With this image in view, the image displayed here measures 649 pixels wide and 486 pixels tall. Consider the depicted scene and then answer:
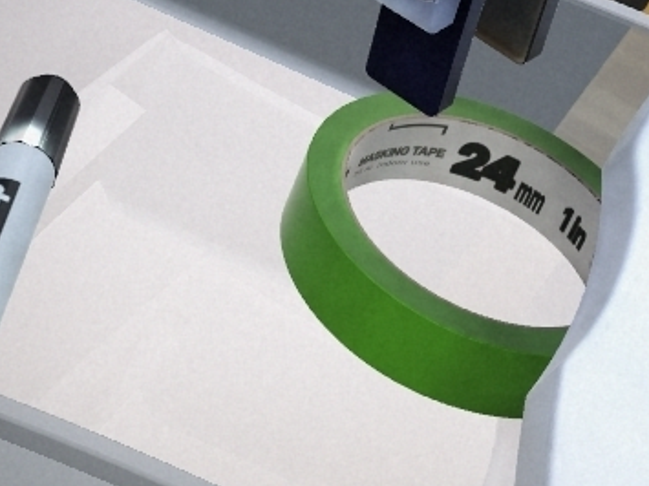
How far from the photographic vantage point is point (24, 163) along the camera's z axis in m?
0.649

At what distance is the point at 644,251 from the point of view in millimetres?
598

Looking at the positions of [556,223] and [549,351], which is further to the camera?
[556,223]

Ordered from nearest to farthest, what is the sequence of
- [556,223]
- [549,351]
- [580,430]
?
1. [580,430]
2. [549,351]
3. [556,223]

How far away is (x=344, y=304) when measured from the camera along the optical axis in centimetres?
65.4

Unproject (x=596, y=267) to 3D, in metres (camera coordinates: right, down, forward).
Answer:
(0.065, 0.006, 0.606)

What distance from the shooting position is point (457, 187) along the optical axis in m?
0.719

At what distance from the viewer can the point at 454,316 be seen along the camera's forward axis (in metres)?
0.643

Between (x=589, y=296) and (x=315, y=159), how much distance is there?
104 mm

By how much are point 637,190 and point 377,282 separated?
72mm

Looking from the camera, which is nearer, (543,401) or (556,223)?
(543,401)

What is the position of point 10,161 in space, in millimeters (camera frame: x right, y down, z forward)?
(-79, -21, 648)

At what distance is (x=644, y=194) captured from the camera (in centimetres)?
61.3

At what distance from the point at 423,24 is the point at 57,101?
0.458 ft

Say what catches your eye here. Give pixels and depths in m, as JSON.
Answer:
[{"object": "green tape roll", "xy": [324, 271], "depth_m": 0.657}]

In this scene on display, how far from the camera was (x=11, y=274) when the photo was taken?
2.054ft

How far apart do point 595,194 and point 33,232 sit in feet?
0.512

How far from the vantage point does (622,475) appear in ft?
1.785
